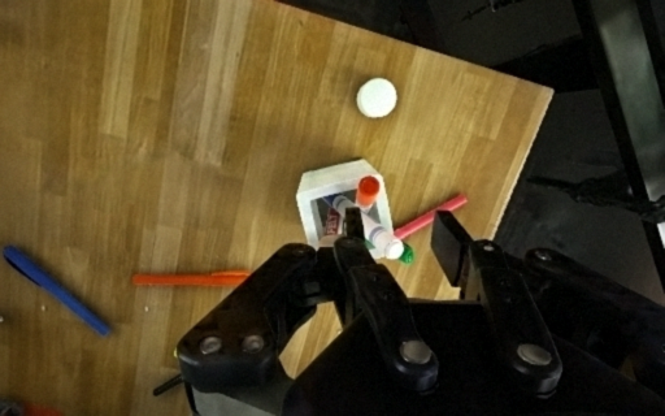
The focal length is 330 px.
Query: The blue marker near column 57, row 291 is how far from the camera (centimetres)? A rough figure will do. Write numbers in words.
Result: thirty-six centimetres
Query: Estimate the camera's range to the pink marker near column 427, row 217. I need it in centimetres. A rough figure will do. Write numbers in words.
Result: thirty-five centimetres
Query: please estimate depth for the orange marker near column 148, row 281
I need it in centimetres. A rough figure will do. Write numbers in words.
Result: thirty-six centimetres
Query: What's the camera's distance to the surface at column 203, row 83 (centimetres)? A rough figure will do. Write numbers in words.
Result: thirty-two centimetres
